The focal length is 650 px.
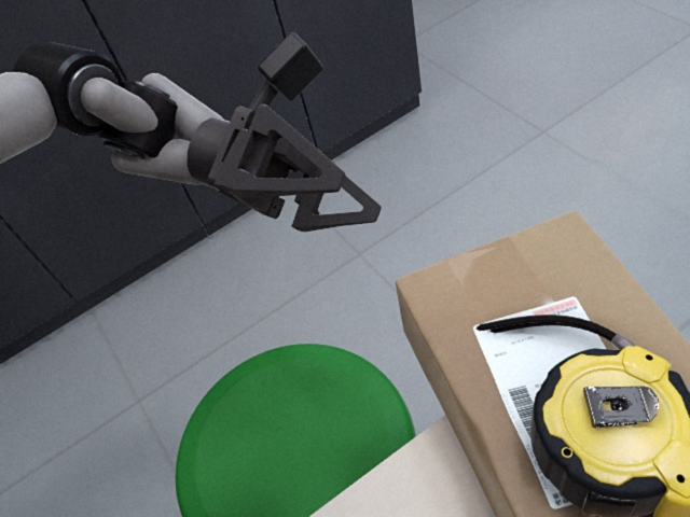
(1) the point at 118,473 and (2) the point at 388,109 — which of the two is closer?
(1) the point at 118,473

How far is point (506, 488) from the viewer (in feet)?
1.242

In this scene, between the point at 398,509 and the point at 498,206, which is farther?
the point at 498,206

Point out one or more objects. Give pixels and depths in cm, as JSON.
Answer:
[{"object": "yellow tape measure", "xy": [642, 449], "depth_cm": 33.9}]

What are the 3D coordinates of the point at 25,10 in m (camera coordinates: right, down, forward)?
(-0.544, -0.423, 1.107)

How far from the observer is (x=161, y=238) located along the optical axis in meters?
1.571

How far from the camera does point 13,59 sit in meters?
1.143

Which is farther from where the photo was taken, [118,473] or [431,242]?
[431,242]

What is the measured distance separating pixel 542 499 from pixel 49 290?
1355mm

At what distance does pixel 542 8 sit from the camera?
2033 mm

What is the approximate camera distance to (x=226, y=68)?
139.6cm

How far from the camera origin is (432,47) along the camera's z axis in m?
2.009

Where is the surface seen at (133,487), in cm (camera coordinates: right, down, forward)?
(-42.1, 45.5, 129.3)

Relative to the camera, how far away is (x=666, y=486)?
32.8 centimetres

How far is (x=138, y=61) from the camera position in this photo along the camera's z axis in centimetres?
127.5

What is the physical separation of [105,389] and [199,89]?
692 millimetres

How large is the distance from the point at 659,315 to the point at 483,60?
1632 mm

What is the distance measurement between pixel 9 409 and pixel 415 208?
105.0 centimetres
